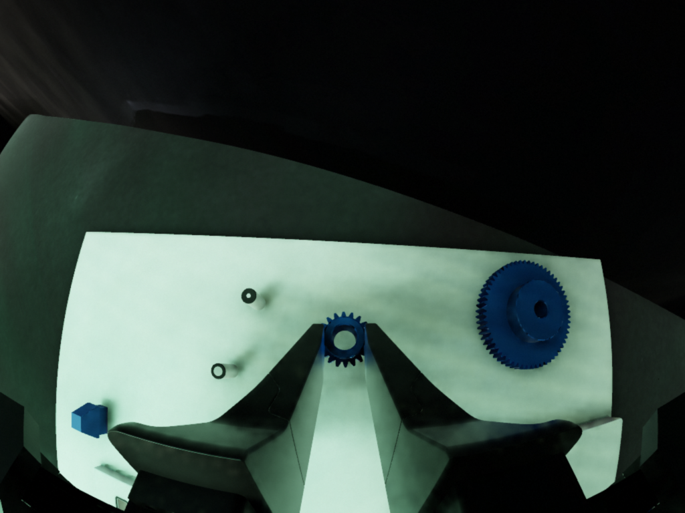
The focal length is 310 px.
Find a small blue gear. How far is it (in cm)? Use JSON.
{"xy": [330, 350], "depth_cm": 10.6}
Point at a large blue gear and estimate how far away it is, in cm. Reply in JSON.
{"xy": [526, 327], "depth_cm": 13.2}
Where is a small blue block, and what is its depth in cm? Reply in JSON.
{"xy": [95, 414], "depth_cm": 12.0}
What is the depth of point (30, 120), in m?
0.25
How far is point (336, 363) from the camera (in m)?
0.11
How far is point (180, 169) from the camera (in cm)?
19.8
